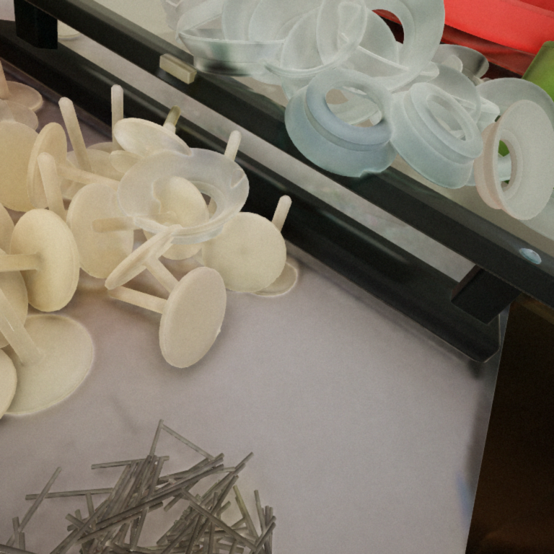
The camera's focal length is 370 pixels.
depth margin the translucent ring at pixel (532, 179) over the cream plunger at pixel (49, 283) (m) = 0.052
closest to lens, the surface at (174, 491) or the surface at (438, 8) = surface at (174, 491)
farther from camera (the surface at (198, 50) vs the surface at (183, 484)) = surface at (198, 50)
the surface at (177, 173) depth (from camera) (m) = 0.158
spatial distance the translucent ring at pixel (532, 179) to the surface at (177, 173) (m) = 0.165
